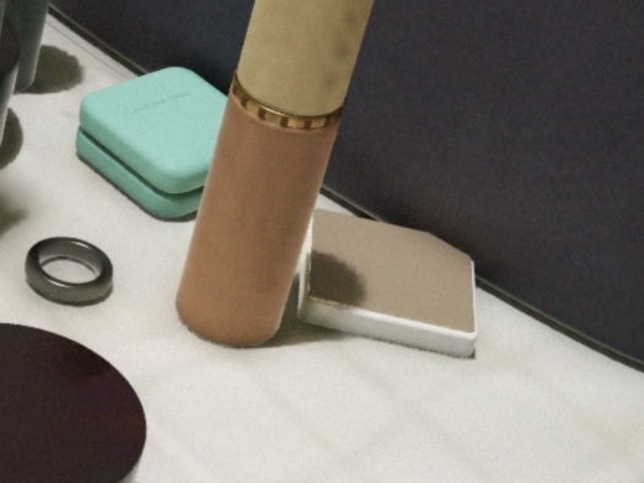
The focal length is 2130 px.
what is distance of the metal ring at (51, 244) to the camera
Reply in plain English.
Answer: The camera depth at the metal ring at (51, 244) is 67.5 cm.
Looking at this photo, what's the depth of the surface at (81, 118)? Reply in plain English.
Answer: Along the camera's viewing axis, the surface at (81, 118) is 72.1 cm out.
i need the depth for the dark maroon compact at (25, 421)
Reply in plain English.
Answer: In camera coordinates, the dark maroon compact at (25, 421) has a depth of 56.4 cm.
